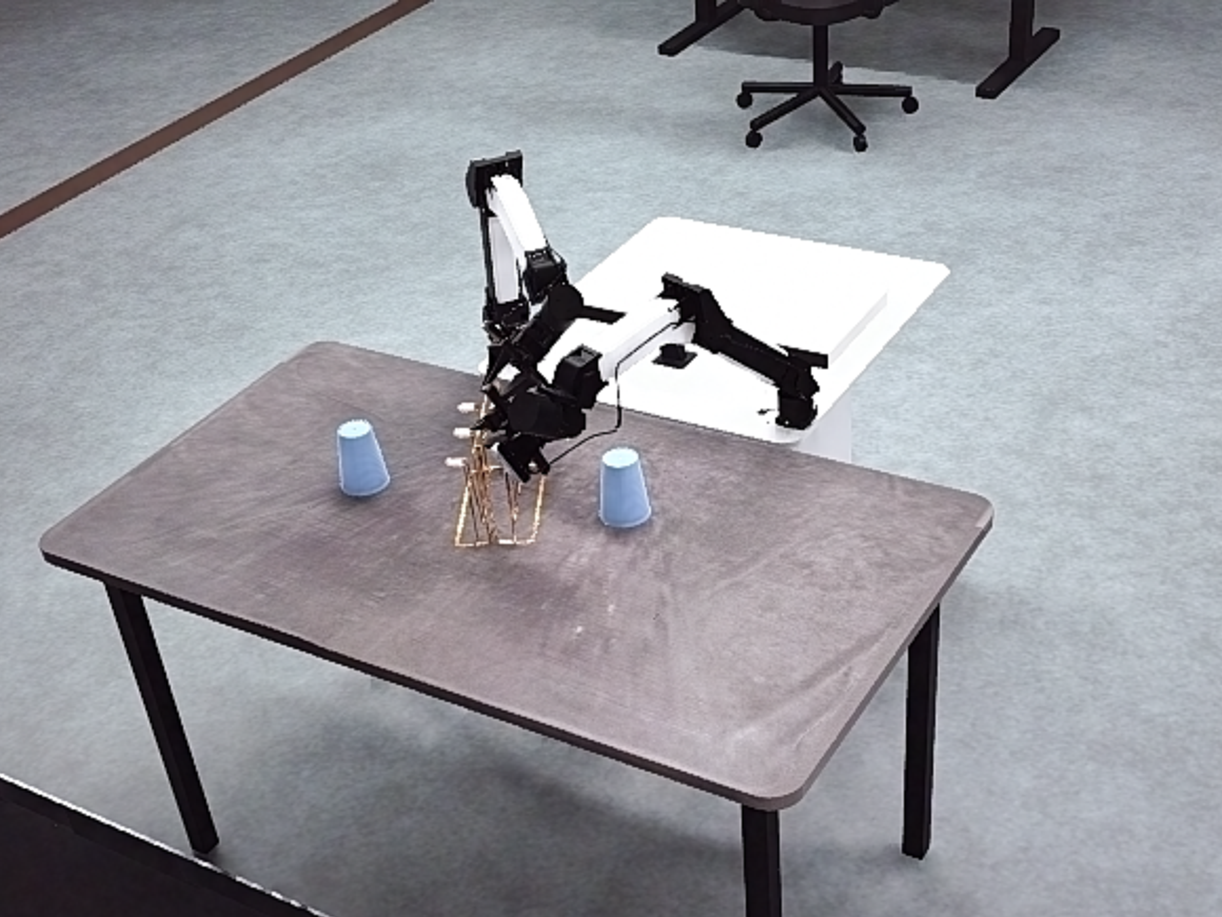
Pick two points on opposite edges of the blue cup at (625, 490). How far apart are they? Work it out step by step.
Actual span ≈ 12.3 cm
Endpoints: (625, 449), (625, 526)
Apparent span = 526 - 449 = 77 px
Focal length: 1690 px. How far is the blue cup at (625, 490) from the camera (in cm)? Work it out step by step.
Depth = focal length * actual span / apparent span = 1690 * 12.3 / 77 = 270.0 cm
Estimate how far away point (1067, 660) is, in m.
3.519
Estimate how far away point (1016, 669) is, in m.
3.511
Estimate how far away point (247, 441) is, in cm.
302.9
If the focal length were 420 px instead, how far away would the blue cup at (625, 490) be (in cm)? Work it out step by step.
Depth = focal length * actual span / apparent span = 420 * 12.3 / 77 = 67.1 cm
